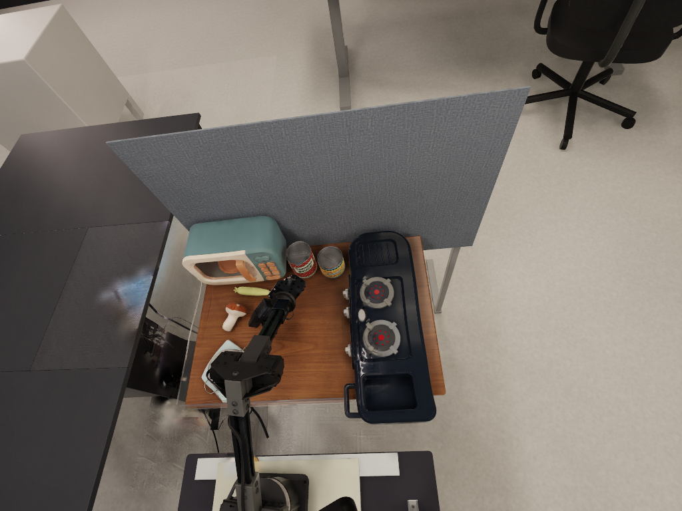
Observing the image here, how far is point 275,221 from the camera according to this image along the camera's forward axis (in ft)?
2.914

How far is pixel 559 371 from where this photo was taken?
1.368 metres

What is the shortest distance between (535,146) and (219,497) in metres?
2.068

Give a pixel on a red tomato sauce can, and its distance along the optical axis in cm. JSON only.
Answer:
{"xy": [300, 266], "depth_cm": 88.3}

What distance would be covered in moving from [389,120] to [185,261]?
0.567 m

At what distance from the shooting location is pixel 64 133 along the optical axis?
1.318m

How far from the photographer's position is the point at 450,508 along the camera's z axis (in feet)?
3.967

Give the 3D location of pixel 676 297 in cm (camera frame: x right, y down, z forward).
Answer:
(136.3, 17.2, 144.0)

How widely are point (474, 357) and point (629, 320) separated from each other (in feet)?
2.084

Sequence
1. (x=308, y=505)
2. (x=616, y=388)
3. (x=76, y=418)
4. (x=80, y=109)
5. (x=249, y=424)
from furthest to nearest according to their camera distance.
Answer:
(x=80, y=109)
(x=616, y=388)
(x=76, y=418)
(x=308, y=505)
(x=249, y=424)

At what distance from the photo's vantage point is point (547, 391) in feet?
4.397

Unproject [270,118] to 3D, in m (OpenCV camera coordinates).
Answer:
(-0.465, -0.901, 2.321)

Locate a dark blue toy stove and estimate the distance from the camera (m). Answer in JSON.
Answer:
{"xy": [381, 377], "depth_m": 0.776}

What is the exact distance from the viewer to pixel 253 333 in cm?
88.8

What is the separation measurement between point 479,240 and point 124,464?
1798 mm

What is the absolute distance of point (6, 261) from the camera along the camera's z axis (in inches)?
41.35

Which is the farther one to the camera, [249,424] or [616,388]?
[616,388]

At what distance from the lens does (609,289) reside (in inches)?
58.77

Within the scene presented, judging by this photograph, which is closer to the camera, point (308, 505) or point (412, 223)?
point (308, 505)
